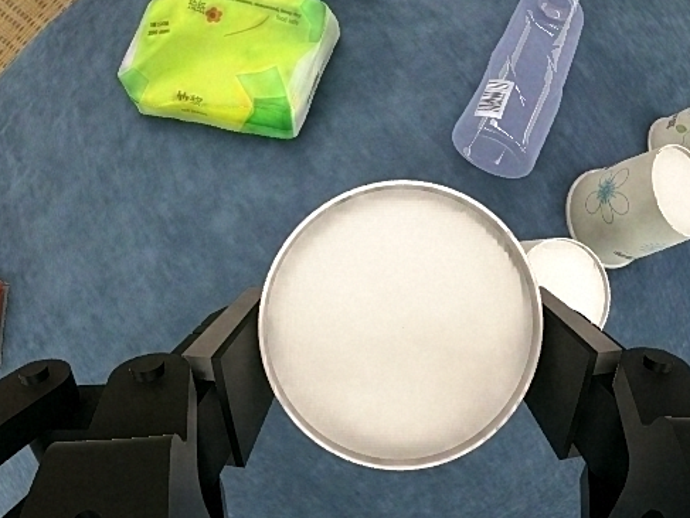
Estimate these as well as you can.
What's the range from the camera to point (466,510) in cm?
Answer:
22.0
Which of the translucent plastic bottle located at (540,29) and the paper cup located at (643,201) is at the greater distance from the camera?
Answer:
translucent plastic bottle
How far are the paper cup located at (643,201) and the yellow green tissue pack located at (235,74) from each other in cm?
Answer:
25.3
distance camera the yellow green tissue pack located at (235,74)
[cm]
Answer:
22.2
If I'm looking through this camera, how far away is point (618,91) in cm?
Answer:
24.1
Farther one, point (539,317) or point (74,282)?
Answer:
point (74,282)
